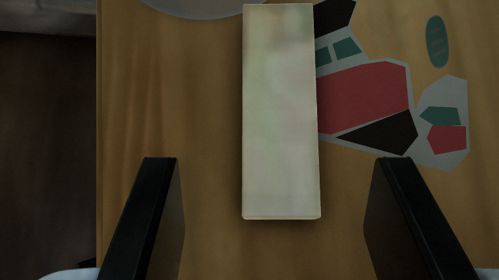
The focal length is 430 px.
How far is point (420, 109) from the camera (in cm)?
15.7
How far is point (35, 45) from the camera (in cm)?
120.0
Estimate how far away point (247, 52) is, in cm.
14.9
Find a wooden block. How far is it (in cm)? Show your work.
Location: (266, 52)
Edges: (281, 4), (281, 219)
Span in the image = 219 - 4 = 215 px
True span: about 7.6 cm
Depth = focal length * true span / span in the image = 430 * 7.6 / 215 = 15.2 cm
